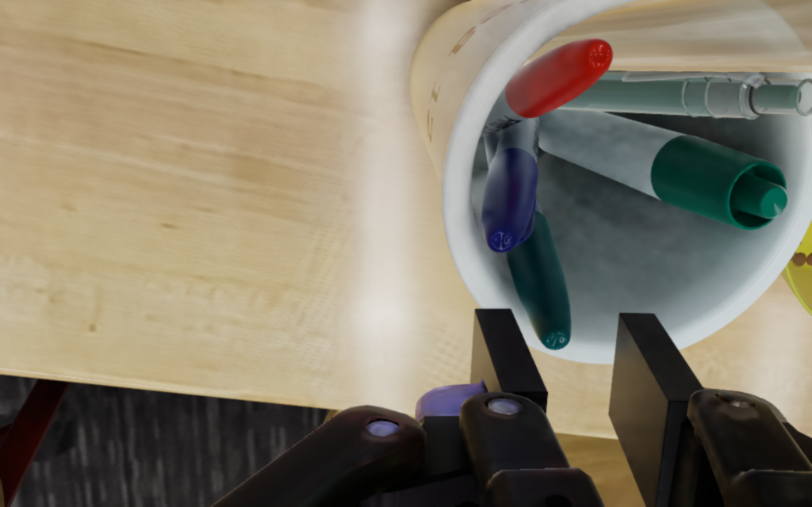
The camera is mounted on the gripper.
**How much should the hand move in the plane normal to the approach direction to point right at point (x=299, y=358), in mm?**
70 mm left, 73 mm down

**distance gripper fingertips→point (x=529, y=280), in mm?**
30 mm

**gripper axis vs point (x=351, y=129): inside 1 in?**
No

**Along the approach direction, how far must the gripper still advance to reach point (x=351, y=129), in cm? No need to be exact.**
16 cm

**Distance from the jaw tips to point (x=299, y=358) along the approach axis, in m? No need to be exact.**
0.16 m

